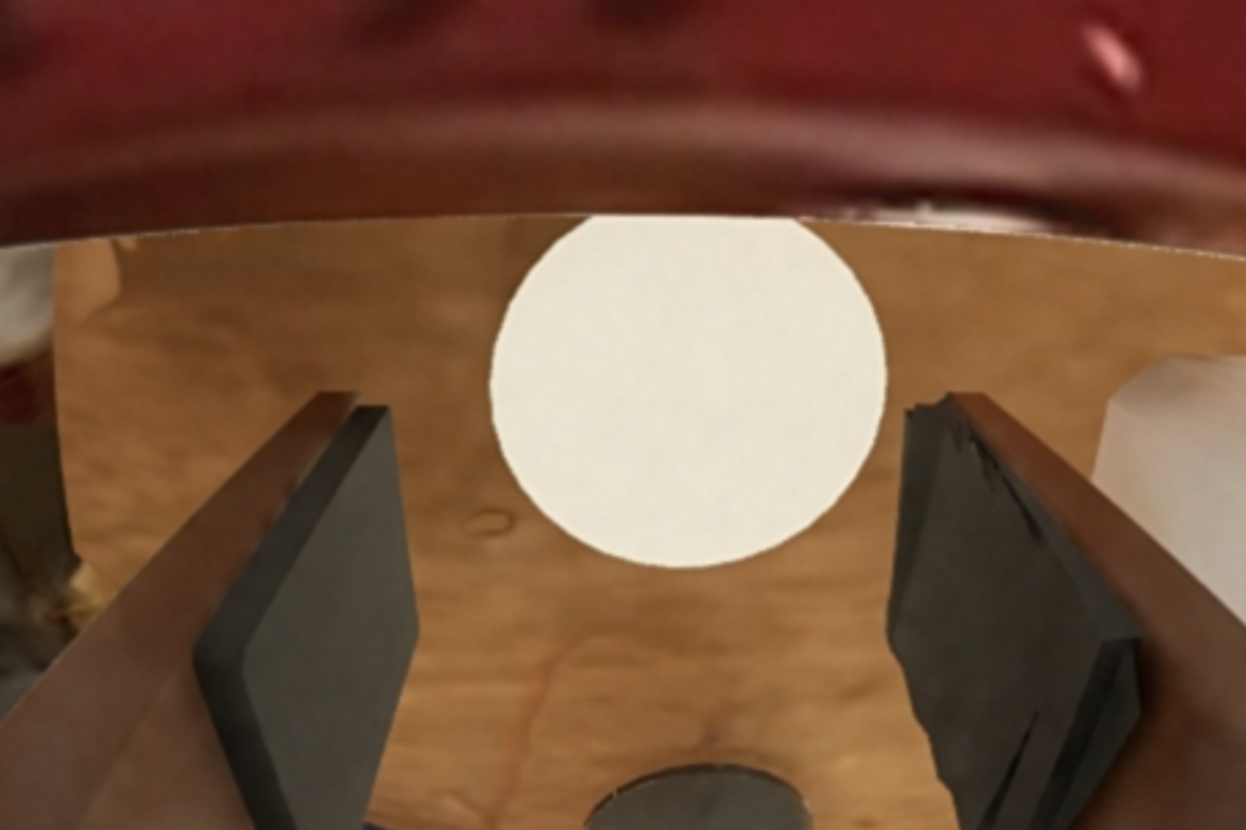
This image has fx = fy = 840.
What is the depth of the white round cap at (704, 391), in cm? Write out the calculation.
True size ≈ 4.1 cm
Endpoints: (490, 391), (884, 391)
Size in the image = 884 - 490 = 394 px
Depth = focal length · true size / size in the image = 840 · 4.1 / 394 = 8.7 cm
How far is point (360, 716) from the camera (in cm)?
6.0
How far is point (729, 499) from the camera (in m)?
0.089
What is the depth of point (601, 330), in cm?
8.2
